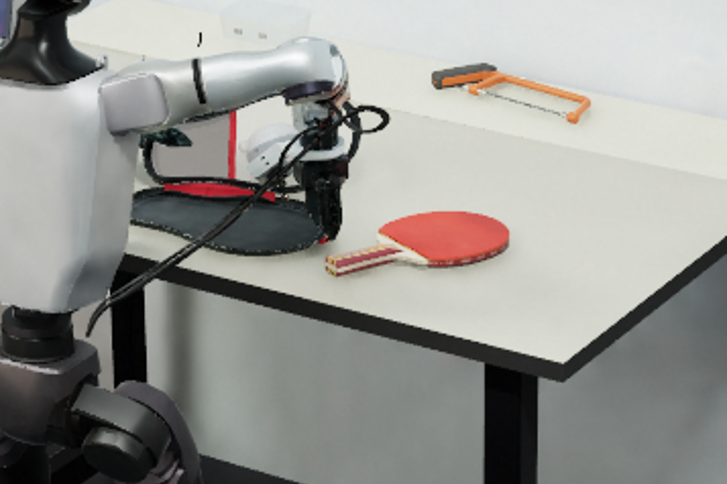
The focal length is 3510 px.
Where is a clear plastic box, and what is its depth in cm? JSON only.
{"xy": [275, 23], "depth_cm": 506.5}
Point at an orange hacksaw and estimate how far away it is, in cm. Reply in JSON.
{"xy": [467, 76], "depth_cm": 491.2}
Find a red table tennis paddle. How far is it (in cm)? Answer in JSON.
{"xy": [453, 240], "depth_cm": 437.5}
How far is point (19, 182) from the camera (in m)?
4.136
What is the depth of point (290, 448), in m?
5.463
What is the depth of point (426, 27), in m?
5.018
